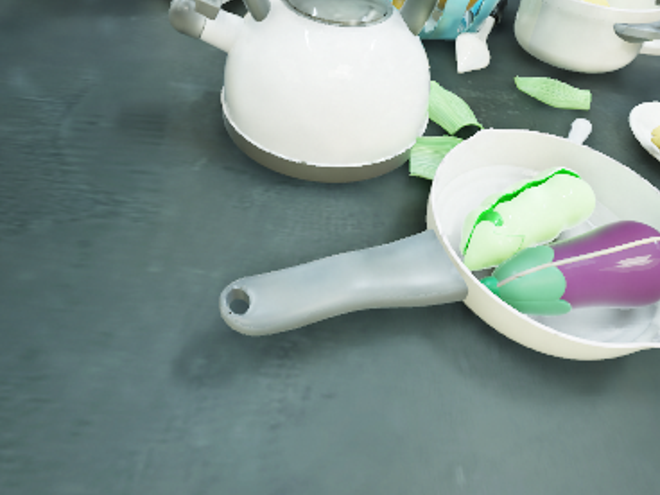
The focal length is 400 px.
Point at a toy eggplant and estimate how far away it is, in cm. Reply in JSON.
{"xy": [574, 280], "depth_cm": 15.5}
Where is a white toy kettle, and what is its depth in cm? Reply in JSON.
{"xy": [350, 101], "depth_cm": 18.8}
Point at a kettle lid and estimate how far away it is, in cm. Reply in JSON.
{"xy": [343, 6], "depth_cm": 18.8}
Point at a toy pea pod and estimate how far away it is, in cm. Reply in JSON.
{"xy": [560, 192], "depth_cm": 18.8}
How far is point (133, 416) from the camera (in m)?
0.131
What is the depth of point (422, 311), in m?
0.172
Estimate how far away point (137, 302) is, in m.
0.157
